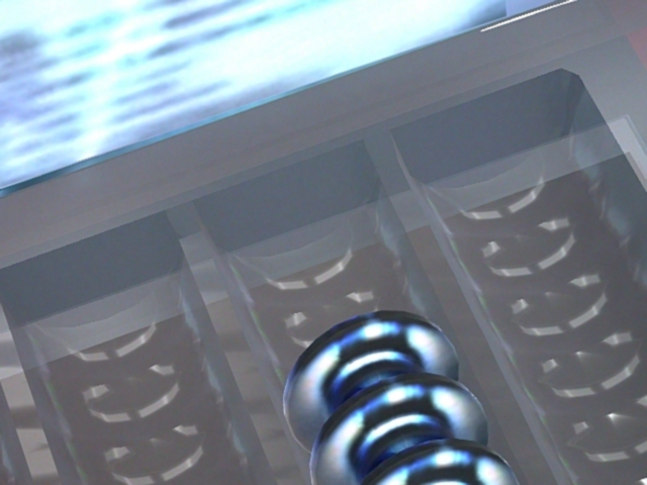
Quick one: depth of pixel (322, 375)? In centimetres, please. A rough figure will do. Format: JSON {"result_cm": 48}
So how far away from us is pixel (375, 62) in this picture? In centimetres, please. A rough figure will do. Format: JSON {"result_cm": 62}
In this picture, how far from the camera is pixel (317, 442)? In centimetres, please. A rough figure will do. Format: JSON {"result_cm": 47}
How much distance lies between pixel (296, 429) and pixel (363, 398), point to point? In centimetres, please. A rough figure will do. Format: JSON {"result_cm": 3}
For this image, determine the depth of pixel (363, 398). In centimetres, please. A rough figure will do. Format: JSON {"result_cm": 47}
